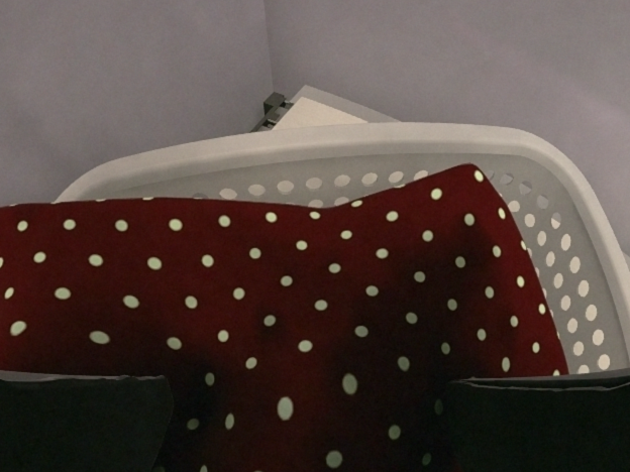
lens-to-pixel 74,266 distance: 0.083 m
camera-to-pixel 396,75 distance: 0.253 m
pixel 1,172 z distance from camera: 0.116 m
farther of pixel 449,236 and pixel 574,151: pixel 574,151
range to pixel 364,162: 0.146 m
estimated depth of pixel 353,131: 0.136 m
